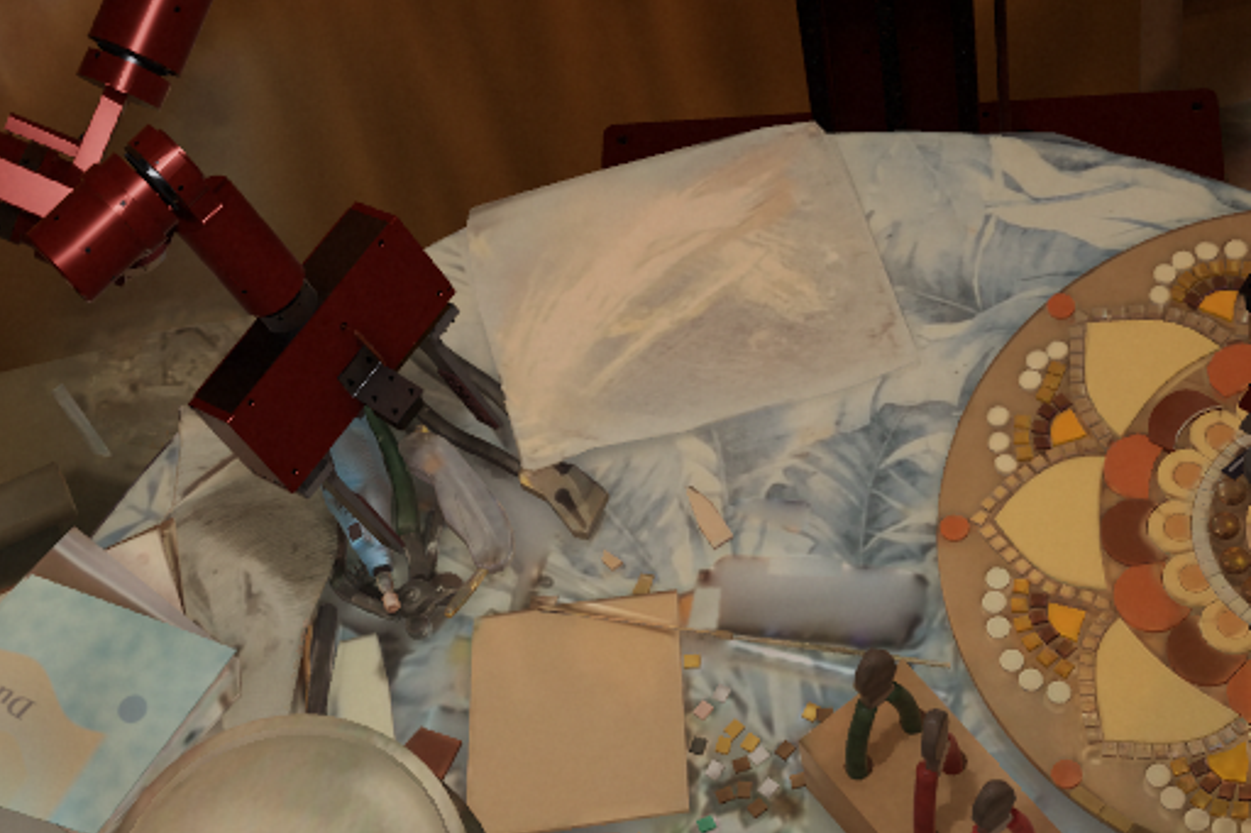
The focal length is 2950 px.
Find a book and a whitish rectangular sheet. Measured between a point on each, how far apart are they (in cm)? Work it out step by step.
Book: at (91, 577), depth ≈ 198.3 cm
Whitish rectangular sheet: at (619, 335), depth ≈ 205.6 cm
Difference across the image ≈ 39.4 cm
Depth difference = 205.6 − 198.3 = 7.3 cm
Total distance = √(difference across the image² + depth difference²) = √(39.4² + 7.3²) = 40.1 cm
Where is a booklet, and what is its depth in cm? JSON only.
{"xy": [84, 731], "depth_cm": 191.8}
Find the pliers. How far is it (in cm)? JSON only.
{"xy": [941, 751], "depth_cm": 168.2}
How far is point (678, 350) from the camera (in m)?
2.04
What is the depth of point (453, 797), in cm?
180.9
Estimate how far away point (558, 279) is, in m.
2.09
